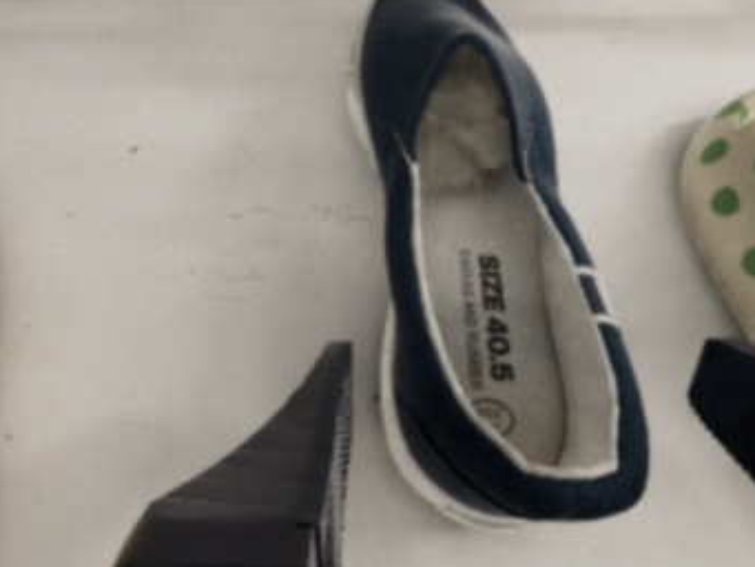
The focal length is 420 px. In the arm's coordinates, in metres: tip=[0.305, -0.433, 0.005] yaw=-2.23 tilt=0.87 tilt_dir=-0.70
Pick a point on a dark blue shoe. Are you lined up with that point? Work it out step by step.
Dark blue shoe: at (497, 335)
Going straight down, the gripper lands at: (479, 389)
Gap right in the picture ≈ 0.009 m
Gap up in the picture ≈ 0.020 m
Picture right, in the arm's axes = (cos(yaw), sin(yaw)) = (cos(-2.23), sin(-2.23)) = (-0.612, -0.790)
Picture up, in the arm's axes = (-sin(yaw), cos(yaw)) = (0.790, -0.612)
Move = gap right · picture right + gap up · picture up = 0.009 · (-0.612, -0.790) + 0.020 · (0.790, -0.612) = (0.010, -0.019) m
Goal = tip + move = (0.305, -0.433) + (0.010, -0.019) = (0.315, -0.452) m
Length of the move = √(0.010² + (-0.019)²) = 0.021 m
Lined up (within 0.02 m)? 0.021 ≥ 0.02, so no
